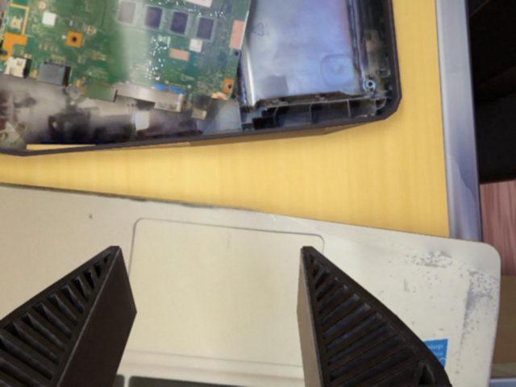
Operator: How far must the fingertips go to be at pixel column 309, row 235, in inches?
Robot: 4.5 in
Operator: Would the gripper still be short of pixel column 1, row 290 after advancing 6 in in the direction it points? (yes/no)
Robot: no
Operator: Relative to the gripper, how far over to the left or right is pixel column 480, row 377, in inches?
Robot: right by 5.5 in
Operator: Where does pixel column 1, row 290 sit, left or right, with respect to the gripper?
Robot: left
Operator: Measured only along the gripper's pointing direction, how far away from the fingertips is pixel column 480, row 377, in inches?
Robot: 1.9 in
